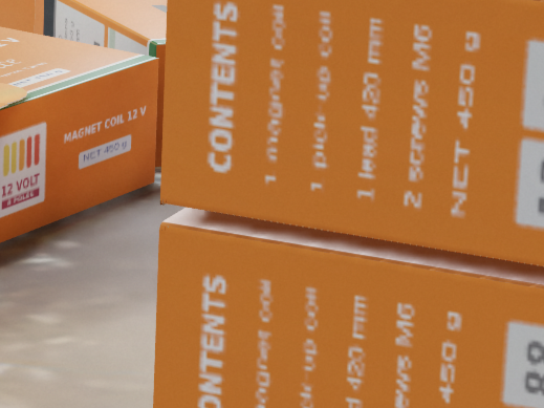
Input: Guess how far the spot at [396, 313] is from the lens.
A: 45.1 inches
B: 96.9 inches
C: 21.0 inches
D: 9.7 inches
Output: C
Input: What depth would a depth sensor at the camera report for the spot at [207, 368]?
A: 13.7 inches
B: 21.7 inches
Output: B
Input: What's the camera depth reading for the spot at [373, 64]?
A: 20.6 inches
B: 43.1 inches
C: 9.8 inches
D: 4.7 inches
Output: A
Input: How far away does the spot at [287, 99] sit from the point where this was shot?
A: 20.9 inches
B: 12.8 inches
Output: A
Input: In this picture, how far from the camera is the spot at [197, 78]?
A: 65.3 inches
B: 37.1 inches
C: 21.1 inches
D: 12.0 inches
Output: C
